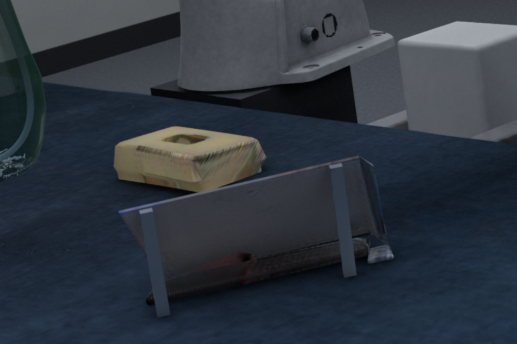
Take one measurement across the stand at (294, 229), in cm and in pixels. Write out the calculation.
Actual span ≈ 15.7 cm
Opposite edges: (148, 263), (382, 209)
Span in pixels = sqrt((382 - 148)^2 + (263 - 209)^2) = 240 px
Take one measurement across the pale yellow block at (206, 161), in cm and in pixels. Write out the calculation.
Actual span ≈ 12.1 cm
Opposite edges: (115, 148), (261, 169)
Span in pixels = sqrt((261 - 115)^2 + (169 - 148)^2) = 148 px
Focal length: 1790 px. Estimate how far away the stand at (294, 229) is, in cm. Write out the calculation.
Depth = focal length * actual span / span in pixels = 1790 * 15.7 / 240 = 117.1 cm
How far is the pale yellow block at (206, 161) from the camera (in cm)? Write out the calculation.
Depth = focal length * actual span / span in pixels = 1790 * 12.1 / 148 = 146.3 cm
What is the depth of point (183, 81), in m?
1.73
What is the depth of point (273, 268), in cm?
115.1
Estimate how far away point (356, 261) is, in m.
1.16
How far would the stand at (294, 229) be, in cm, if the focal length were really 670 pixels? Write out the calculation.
Depth = focal length * actual span / span in pixels = 670 * 15.7 / 240 = 43.8 cm
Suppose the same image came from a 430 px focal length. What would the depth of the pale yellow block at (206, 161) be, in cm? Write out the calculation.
Depth = focal length * actual span / span in pixels = 430 * 12.1 / 148 = 35.2 cm
